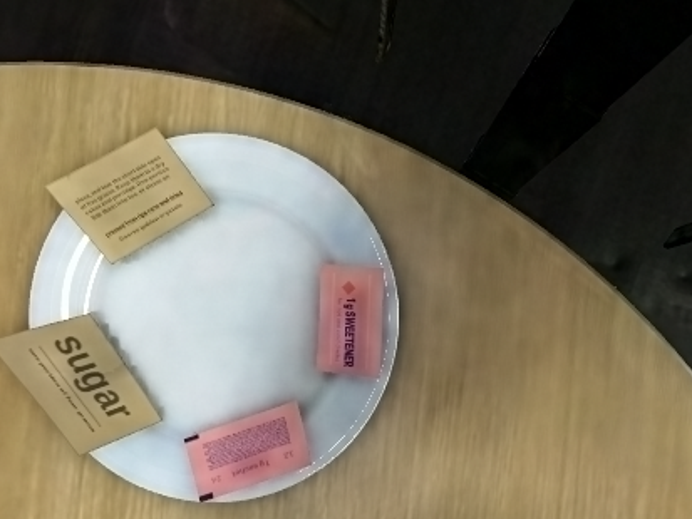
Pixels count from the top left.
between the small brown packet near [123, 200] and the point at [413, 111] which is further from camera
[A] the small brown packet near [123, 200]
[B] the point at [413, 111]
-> [B]
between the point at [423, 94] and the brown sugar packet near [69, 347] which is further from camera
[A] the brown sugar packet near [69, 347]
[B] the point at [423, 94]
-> [B]
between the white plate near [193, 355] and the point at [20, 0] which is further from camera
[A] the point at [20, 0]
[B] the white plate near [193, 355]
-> [A]
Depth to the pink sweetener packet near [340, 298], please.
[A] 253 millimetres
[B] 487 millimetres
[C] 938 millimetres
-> [A]
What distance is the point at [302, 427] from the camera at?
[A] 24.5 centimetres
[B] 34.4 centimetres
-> [A]
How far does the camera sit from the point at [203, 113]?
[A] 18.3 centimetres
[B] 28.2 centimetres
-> [B]
